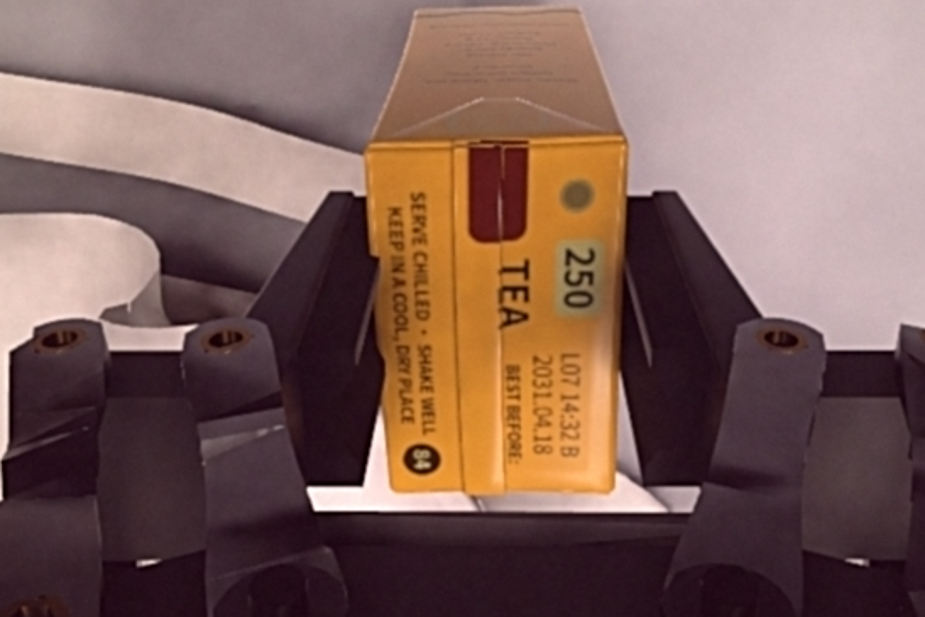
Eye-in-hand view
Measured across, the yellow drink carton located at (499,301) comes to 3.9 centimetres.
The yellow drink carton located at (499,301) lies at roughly 15.6 centimetres from the camera.
